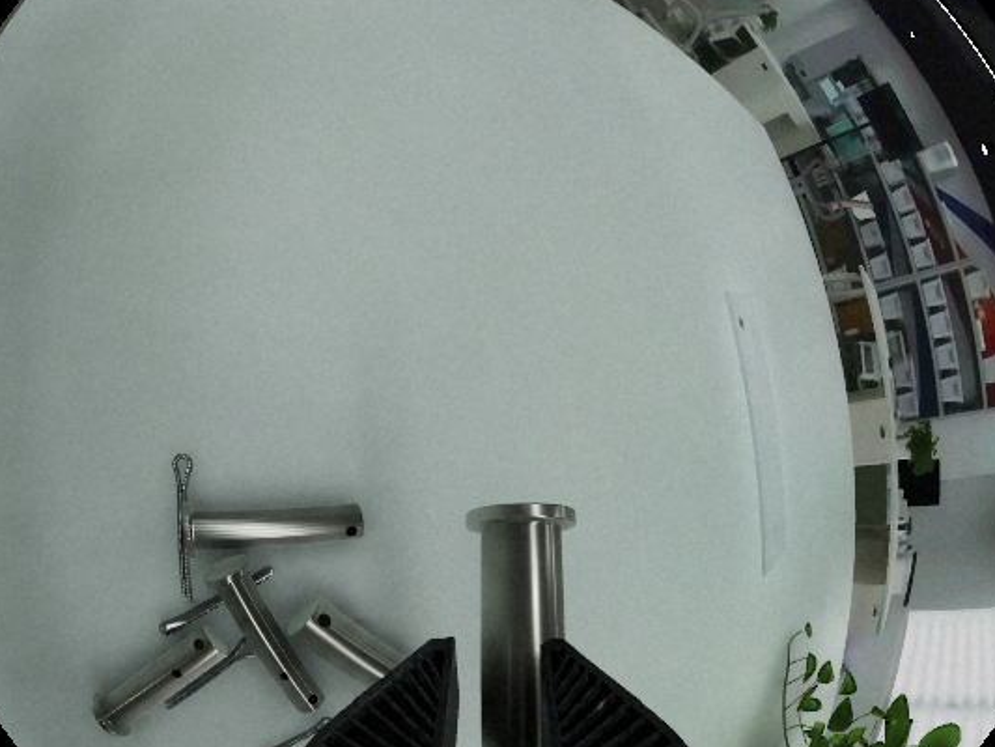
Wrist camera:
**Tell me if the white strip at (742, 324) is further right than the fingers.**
Yes

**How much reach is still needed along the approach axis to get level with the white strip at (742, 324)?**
About 298 millimetres.

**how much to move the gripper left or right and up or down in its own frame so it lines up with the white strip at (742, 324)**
Right by 232 millimetres, up by 49 millimetres.

